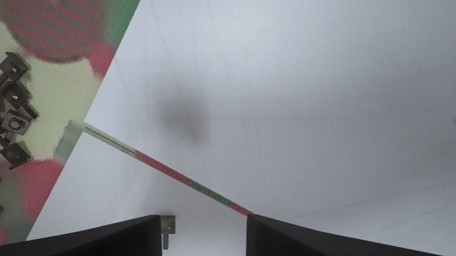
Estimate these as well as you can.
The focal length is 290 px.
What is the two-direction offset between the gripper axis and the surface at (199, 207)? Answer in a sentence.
To center the surface at (199, 207) on the tool axis, the gripper moves 0.3 cm to the left and 1.1 cm down.
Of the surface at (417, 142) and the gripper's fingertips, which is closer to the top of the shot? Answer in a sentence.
The surface at (417, 142) is nearer the top of the shot than the gripper's fingertips.
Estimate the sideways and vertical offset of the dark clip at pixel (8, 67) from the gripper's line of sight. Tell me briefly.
7.3 cm to the left and 4.7 cm up.
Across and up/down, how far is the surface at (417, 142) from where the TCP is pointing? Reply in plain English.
8.6 cm to the right and 1.7 cm up, then it's aligned.
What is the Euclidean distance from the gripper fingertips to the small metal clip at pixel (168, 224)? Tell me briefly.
About 4.4 cm straight-line.
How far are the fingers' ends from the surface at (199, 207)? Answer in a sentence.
The surface at (199, 207) is 4.3 cm away.
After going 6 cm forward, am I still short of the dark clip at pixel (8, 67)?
No.
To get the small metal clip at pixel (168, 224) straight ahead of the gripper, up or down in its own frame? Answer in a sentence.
For pointing at the small metal clip at pixel (168, 224), the required vertical shift in the tool frame is down.
